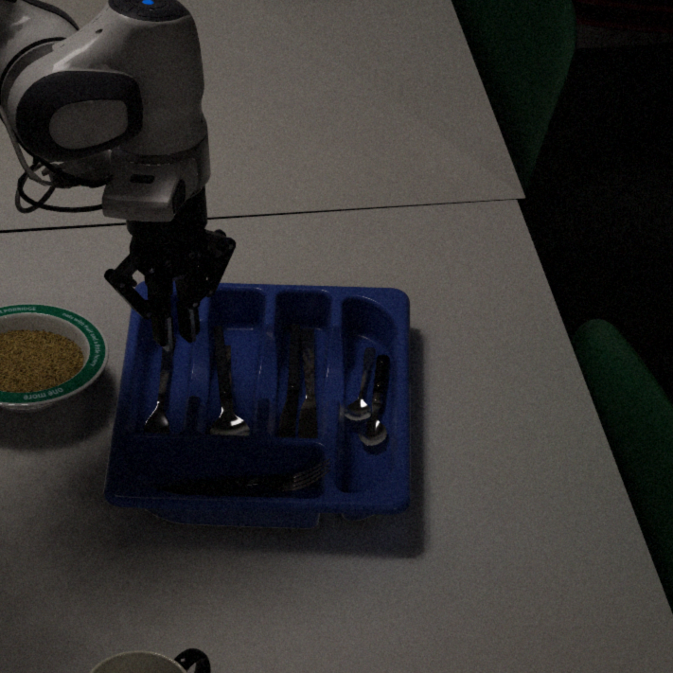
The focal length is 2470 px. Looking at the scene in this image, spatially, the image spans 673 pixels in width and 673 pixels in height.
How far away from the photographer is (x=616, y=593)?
225.5 cm

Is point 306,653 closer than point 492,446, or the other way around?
point 306,653

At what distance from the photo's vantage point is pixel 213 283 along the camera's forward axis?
2.321m

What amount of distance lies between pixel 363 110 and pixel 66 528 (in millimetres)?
802

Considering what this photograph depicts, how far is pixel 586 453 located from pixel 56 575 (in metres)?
0.534

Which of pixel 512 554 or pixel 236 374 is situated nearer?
pixel 512 554

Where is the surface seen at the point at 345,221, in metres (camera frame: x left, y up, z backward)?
(-0.010, 0.126, -2.721)

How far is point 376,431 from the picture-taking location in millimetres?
2425

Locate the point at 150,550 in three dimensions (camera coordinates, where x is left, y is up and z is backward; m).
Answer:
(0.172, -0.198, -2.285)

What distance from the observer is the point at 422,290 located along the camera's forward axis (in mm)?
2623

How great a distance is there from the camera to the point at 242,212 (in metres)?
2.731

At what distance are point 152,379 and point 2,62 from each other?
0.437 m

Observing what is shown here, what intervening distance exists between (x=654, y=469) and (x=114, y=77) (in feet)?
2.291

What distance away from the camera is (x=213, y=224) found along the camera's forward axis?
271.0cm

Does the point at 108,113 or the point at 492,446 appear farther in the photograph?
the point at 492,446

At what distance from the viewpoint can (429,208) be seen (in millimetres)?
2746

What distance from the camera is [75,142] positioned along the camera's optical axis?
7.004ft
